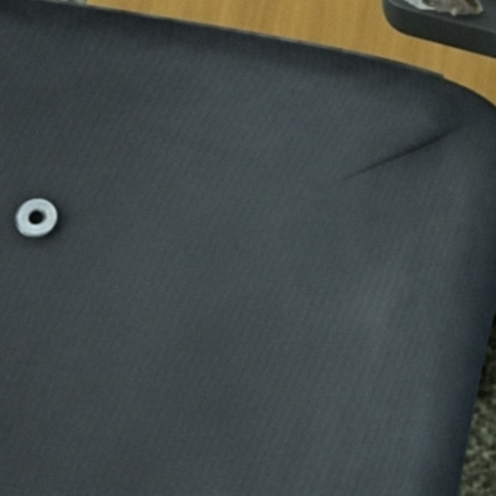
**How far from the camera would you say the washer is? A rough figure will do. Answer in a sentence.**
The range from the camera to the washer is 1.6 m.

